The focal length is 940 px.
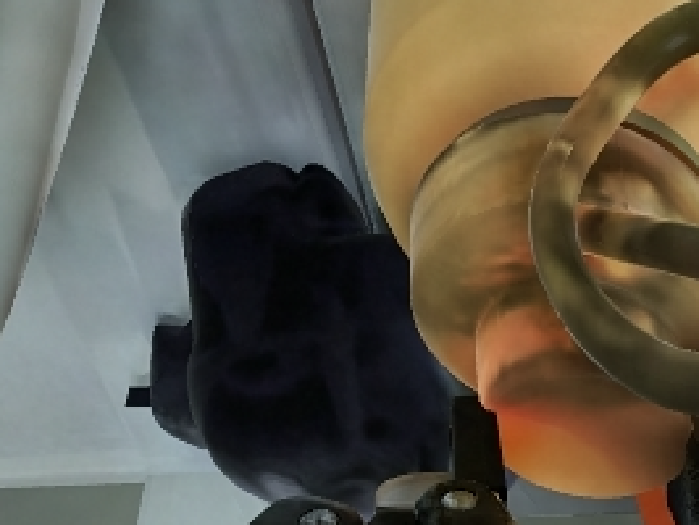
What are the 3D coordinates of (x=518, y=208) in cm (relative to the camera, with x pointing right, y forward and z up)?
(2.8, 15.1, 0.9)

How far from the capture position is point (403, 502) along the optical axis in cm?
13.4

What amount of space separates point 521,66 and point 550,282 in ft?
0.18

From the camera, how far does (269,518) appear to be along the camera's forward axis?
4.74 inches

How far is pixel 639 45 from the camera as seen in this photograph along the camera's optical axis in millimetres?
137

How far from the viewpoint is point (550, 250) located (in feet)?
0.41

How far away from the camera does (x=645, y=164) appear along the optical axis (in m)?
0.15

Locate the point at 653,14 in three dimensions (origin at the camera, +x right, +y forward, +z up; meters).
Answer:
(0.053, 0.160, 0.043)

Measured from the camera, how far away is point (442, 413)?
0.42m

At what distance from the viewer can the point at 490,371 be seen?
158 mm

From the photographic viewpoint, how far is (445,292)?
0.547 ft

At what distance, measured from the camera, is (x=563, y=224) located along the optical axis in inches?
4.98

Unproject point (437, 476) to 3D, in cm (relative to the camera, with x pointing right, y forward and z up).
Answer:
(1.4, 14.3, -3.3)

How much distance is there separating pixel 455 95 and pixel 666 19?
0.143 ft
